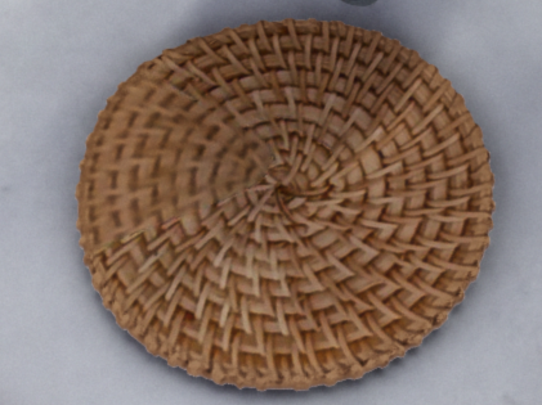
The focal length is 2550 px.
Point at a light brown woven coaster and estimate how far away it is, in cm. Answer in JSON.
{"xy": [371, 230], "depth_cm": 61.2}
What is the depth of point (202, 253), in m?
0.615
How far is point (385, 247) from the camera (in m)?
0.610
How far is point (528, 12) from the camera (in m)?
0.641
